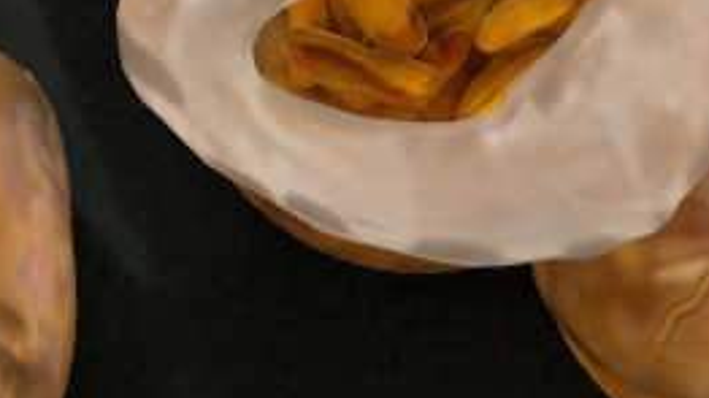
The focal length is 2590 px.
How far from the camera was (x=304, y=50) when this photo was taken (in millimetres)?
738

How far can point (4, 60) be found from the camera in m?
0.780

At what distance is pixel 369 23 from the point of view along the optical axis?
2.422ft

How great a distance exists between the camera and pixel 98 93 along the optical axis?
2.767ft

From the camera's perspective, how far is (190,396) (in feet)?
2.740

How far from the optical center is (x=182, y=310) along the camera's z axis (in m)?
0.837

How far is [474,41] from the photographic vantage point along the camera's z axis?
75.0 centimetres

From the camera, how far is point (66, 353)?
779 millimetres

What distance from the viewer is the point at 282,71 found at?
0.761 meters
